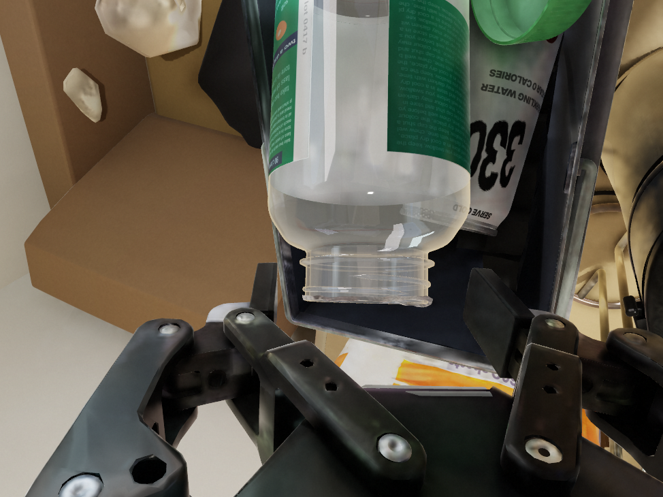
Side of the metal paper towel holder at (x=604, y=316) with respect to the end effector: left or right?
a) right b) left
a
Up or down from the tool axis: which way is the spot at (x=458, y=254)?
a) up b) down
b
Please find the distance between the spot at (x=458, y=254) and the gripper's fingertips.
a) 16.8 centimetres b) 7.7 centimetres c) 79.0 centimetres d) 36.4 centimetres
a
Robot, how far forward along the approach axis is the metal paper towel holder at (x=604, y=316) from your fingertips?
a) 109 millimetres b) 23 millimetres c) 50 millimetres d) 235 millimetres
d
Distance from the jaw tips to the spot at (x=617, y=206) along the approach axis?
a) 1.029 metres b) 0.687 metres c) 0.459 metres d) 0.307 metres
d
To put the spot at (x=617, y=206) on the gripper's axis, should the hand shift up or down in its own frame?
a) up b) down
b
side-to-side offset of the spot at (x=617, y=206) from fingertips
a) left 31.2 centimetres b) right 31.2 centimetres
b
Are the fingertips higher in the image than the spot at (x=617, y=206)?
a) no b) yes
a
